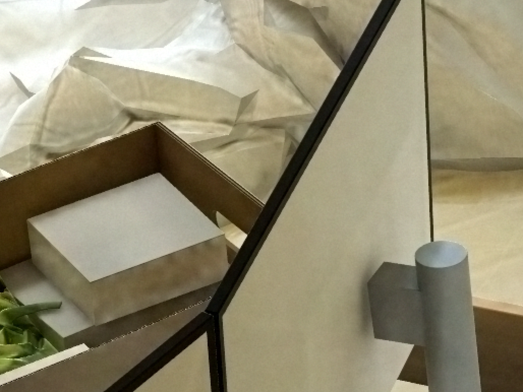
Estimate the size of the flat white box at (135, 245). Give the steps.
True size: about 17.2 cm
Edge pixels: (47, 277), (209, 220)
Size in the image = sqrt((209 - 47)^2 + (277 - 220)^2) = 172 px
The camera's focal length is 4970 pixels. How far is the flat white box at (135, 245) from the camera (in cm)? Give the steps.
Distance = focal length * true size / size in the image = 4970 * 17.2 / 172 = 497.0 cm
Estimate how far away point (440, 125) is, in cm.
582.7
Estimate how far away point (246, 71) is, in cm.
589.7
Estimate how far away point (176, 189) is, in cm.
499.3
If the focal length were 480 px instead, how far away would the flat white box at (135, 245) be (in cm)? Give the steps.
Distance = focal length * true size / size in the image = 480 * 17.2 / 172 = 48.0 cm
